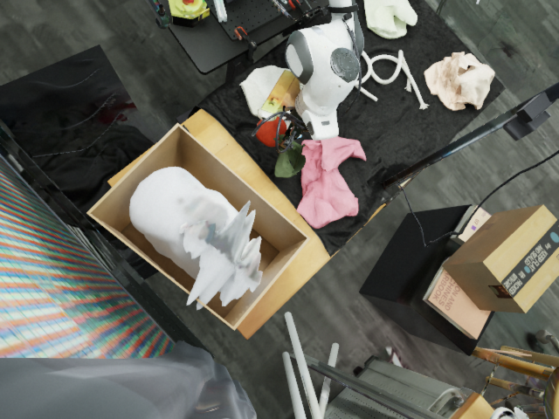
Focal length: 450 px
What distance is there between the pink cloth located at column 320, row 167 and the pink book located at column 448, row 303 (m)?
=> 0.82
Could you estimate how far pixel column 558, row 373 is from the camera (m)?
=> 1.50
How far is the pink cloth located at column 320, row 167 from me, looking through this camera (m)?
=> 1.33
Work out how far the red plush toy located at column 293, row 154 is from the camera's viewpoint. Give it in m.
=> 1.24
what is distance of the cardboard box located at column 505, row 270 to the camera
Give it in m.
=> 1.50
